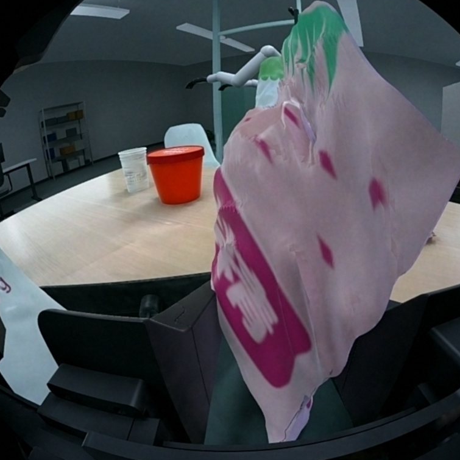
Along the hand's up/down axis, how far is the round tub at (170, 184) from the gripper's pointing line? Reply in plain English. I'd say 0.025 m up.
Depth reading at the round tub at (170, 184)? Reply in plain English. I'd estimate 0.431 m.
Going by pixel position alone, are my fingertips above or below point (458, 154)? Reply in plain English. The fingertips appear below point (458, 154) in the picture.
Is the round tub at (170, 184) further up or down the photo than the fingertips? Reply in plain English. The round tub at (170, 184) is further up in the photo.
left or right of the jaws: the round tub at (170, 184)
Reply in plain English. Left!
